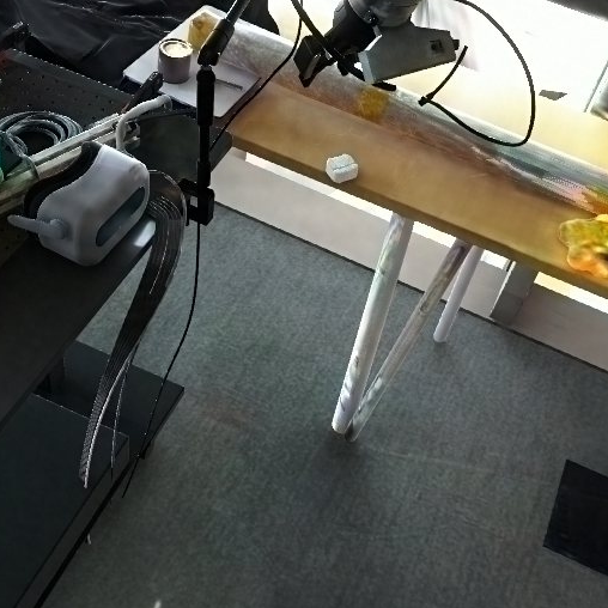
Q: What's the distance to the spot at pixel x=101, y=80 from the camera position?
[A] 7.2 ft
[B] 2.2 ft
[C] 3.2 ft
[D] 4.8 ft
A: D
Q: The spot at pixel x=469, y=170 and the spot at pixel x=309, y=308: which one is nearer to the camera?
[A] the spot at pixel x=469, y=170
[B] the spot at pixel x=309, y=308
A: A
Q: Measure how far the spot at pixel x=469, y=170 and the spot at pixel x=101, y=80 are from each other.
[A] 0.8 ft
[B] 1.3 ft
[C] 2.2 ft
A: C
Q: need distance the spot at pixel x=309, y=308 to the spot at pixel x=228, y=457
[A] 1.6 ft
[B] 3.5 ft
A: A
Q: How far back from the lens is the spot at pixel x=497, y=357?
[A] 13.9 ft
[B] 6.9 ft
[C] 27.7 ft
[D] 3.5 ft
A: B
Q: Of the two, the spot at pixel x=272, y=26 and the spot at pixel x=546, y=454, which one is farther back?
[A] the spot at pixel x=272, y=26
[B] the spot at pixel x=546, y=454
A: B
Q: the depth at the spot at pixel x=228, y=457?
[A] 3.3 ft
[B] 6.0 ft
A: B
